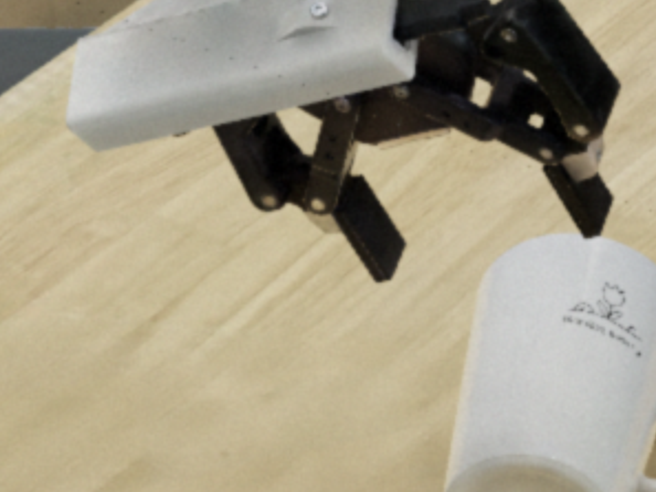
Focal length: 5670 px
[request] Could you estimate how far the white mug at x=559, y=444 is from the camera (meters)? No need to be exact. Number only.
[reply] 2.1
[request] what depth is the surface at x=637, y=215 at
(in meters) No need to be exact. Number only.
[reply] 2.4
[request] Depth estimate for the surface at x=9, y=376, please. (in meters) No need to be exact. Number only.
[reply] 2.3
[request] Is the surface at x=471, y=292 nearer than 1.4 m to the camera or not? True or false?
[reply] False
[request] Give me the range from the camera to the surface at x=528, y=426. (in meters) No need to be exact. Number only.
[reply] 2.1
